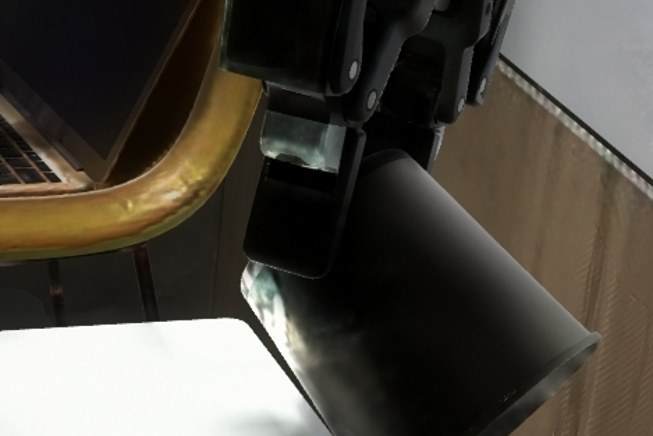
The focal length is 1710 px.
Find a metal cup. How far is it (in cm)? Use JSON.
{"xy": [444, 297], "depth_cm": 40.9}
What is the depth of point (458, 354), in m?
0.404
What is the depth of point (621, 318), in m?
1.015
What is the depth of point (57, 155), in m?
1.266
